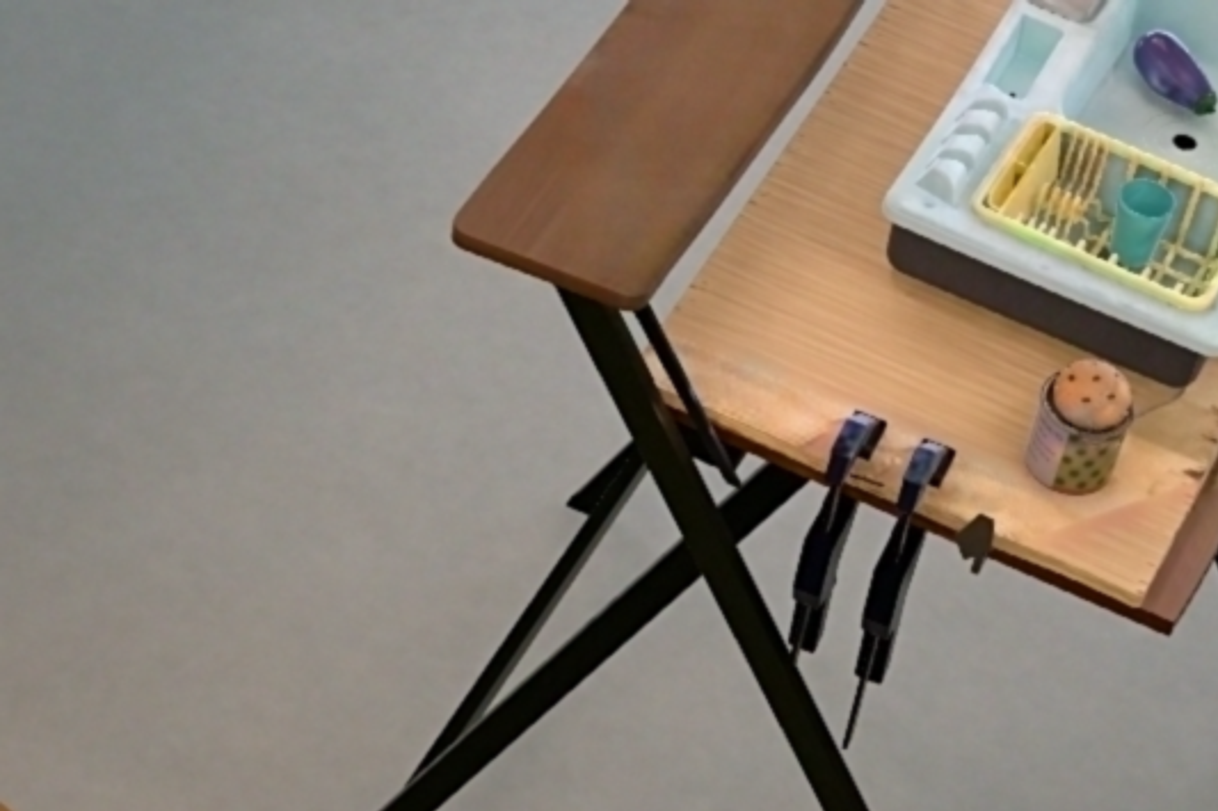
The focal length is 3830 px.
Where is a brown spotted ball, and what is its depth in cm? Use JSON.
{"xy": [1107, 394], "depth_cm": 257.3}
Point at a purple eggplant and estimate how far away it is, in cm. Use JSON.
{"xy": [1182, 81], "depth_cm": 286.6}
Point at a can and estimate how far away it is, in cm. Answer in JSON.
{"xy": [1086, 476], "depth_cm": 260.4}
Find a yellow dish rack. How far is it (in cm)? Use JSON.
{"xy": [1027, 151], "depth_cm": 274.0}
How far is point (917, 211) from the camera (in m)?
2.673
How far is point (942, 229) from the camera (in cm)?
266.5
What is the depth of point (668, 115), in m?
2.682
